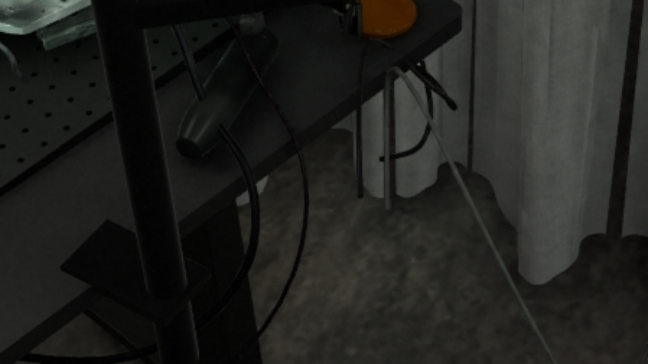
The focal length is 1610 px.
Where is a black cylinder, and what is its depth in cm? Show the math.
Position in the image: (222, 94)
Endpoints: (206, 95), (236, 115)
Size in pixels = sqrt((236 - 206)**2 + (115 - 95)**2) = 36 px
Physical size ~ 3.2 cm
Distance = focal length * physical size / size in pixels = 1610 * 3.2 / 36 = 143.1 cm
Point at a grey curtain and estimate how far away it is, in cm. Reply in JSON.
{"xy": [543, 67], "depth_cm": 202.9}
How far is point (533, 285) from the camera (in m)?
2.327
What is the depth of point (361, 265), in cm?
237.8
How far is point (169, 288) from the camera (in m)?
1.235
